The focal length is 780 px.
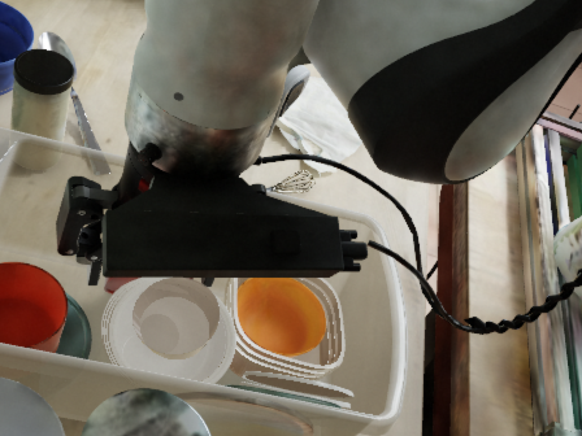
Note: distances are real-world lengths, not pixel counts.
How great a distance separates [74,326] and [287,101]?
24.8 cm

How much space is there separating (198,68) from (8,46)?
473mm

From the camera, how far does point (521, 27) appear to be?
36.5 cm

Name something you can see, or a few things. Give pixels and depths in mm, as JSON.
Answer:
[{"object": "spoon", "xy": [87, 142], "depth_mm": 733}]

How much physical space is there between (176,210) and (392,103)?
13.7 cm

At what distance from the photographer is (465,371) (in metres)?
0.782

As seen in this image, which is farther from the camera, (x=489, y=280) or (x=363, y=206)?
(x=489, y=280)

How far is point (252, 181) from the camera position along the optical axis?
78.0 cm

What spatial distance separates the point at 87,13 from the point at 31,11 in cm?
6.2

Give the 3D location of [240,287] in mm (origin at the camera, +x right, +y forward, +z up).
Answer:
(-41, 633, -57)

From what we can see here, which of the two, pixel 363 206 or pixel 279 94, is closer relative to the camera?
pixel 279 94

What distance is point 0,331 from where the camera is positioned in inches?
22.26

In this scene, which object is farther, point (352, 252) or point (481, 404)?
point (481, 404)

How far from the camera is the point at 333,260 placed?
0.458 metres

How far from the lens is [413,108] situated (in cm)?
37.2

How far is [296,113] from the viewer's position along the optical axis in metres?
0.864

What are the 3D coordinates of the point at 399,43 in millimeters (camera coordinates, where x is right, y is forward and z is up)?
(52, 380, 84)

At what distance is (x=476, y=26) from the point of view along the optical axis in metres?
0.372
